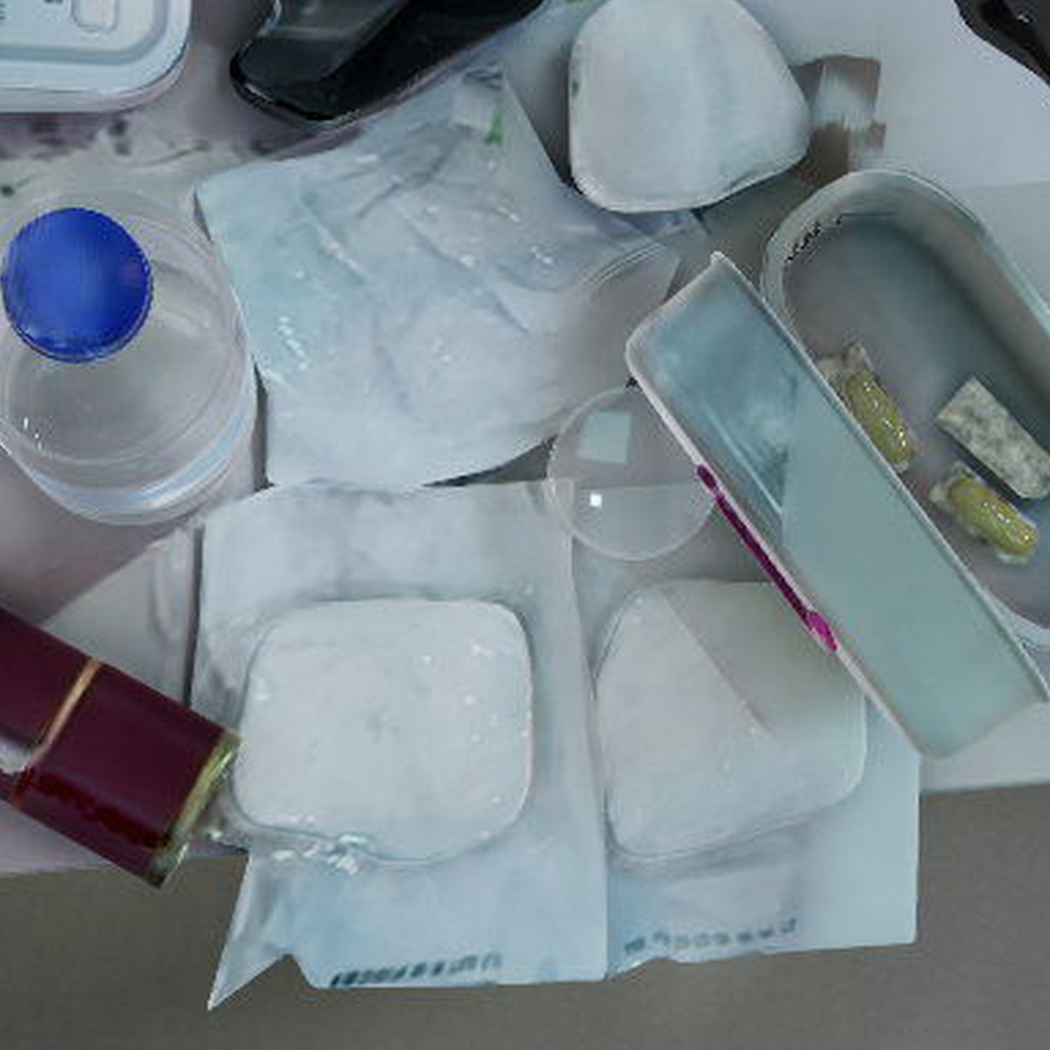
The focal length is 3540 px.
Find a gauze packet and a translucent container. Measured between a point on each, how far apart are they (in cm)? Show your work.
Gauze packet: at (455, 643), depth ~ 97.0 cm
Translucent container: at (865, 537), depth ~ 89.2 cm
Difference across the image ~ 11.5 cm
Depth difference = 97.0 - 89.2 = 7.8 cm
Distance = sqrt(difference across the image**2 + depth difference**2) = sqrt(11.5**2 + 7.8**2) = 13.9 cm
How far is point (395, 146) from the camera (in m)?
1.002
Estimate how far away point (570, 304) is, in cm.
99.5
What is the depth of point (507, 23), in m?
1.005
